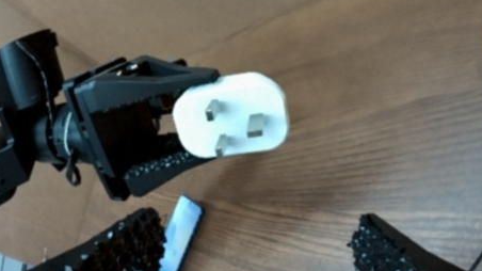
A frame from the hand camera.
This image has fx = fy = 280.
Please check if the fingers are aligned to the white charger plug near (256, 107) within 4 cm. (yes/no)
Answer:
Yes
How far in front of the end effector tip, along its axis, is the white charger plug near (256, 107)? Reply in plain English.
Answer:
7.6 cm or so.
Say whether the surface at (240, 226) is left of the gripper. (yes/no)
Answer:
Yes
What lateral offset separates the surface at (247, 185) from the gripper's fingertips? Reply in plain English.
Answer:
Roughly 2.6 cm to the left.
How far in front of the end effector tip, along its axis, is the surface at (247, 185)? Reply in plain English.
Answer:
Close to 22.5 cm.
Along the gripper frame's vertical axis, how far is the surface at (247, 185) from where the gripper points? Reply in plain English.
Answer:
Move 15.2 cm down.
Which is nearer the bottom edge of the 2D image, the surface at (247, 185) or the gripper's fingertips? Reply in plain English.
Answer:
The gripper's fingertips are closer to the bottom edge than the surface at (247, 185).
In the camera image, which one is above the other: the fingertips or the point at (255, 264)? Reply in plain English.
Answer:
The fingertips appear above the point at (255, 264) in the camera image.
